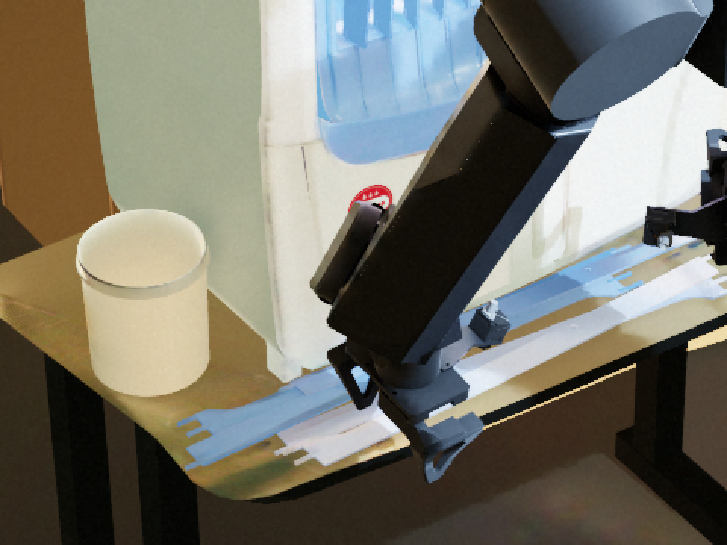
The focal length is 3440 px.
Guess how far the blue strip at x=221, y=445 is from the lens. (Unit: metres) Leave out the unit.
3.06
How far is the blue strip at x=221, y=445 away from the small white bucket at x=123, y=259 in metres? Leave out the unit.
0.22
How far into the scene is the small white bucket at x=123, y=259, counting from the camera in metres? Leave out the unit.
3.16
Checking: how far is pixel x=303, y=407 from pixel x=453, y=53 in metres? Leave out the unit.
0.36
what is distance of pixel x=556, y=305 to the camera
(Unit: metres) Leave out the unit.
3.22
If you measured straight from pixel x=556, y=305 to pixel x=386, y=326 with a ruler, what would you get in metres? Leave out the unit.
0.64
Distance of pixel x=297, y=150 from the lens in metres? Leave out the unit.
2.97
Need to know if pixel x=386, y=326 is further from the camera than pixel x=162, y=208.
No
